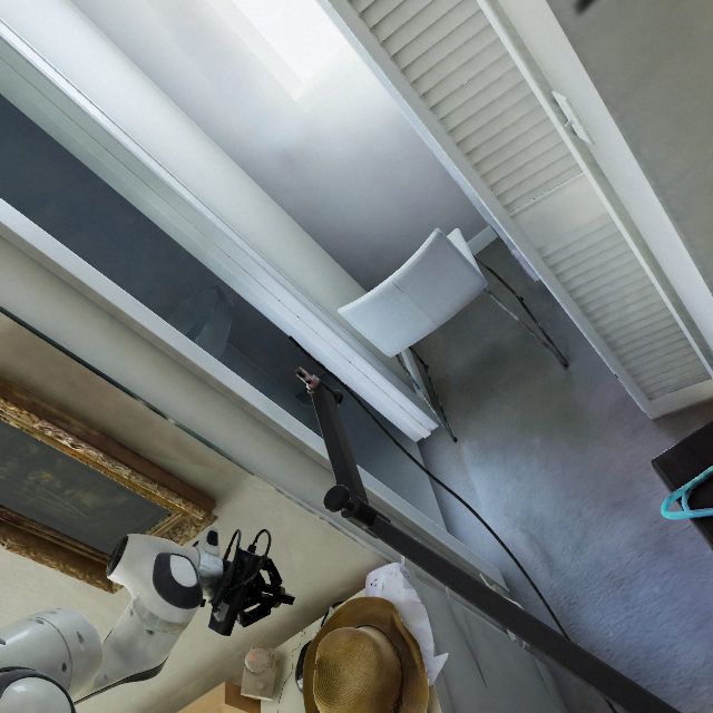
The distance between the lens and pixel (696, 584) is 1.62 meters.
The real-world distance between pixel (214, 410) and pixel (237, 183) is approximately 1.52 meters.
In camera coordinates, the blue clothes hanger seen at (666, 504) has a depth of 0.97 meters.
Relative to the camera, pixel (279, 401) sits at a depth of 3.08 meters.
